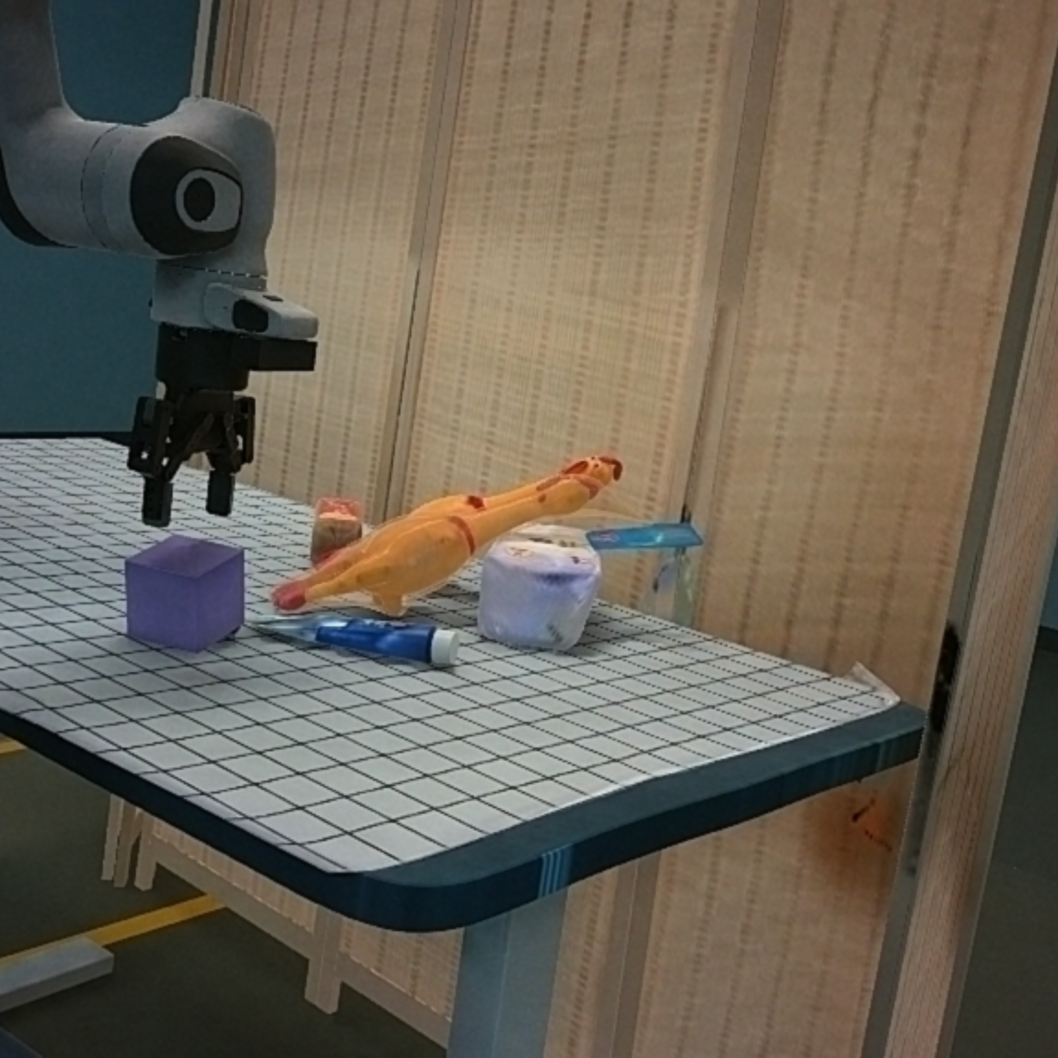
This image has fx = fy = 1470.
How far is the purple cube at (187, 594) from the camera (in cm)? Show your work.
Real size ~ 9.8 cm
Edge pixels: (124, 594), (244, 594)
Size in pixels = 244 - 124 = 120 px
Distance from the camera = focal length * real size / size in pixels = 1470 * 9.8 / 120 = 120.1 cm
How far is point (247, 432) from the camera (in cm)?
127.2
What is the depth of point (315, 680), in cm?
119.5
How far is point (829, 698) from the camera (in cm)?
137.0
